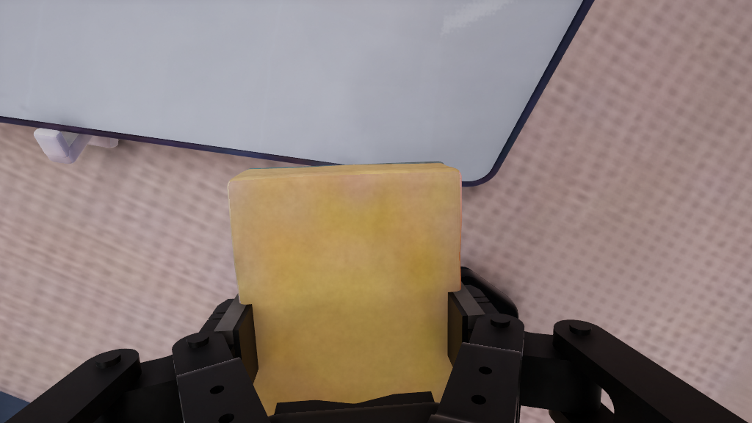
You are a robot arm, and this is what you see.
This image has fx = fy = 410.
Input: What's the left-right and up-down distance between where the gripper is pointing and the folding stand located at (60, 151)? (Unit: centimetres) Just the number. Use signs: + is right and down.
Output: -14.1, -5.1
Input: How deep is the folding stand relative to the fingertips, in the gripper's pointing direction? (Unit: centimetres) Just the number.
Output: 7.6
